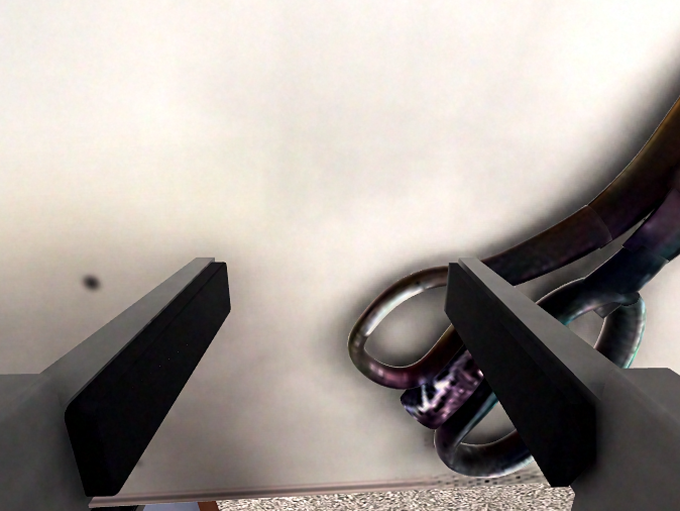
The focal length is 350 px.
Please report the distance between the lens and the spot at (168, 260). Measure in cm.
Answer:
Close to 11.9 cm.
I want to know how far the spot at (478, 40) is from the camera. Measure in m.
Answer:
The camera is 0.096 m from the spot at (478, 40).
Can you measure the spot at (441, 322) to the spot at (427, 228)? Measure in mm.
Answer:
About 36 mm.
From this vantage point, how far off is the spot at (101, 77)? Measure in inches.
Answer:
The spot at (101, 77) sits about 4.0 in away.
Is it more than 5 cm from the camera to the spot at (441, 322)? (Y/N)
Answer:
Y
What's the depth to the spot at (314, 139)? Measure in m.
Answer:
Close to 0.105 m.
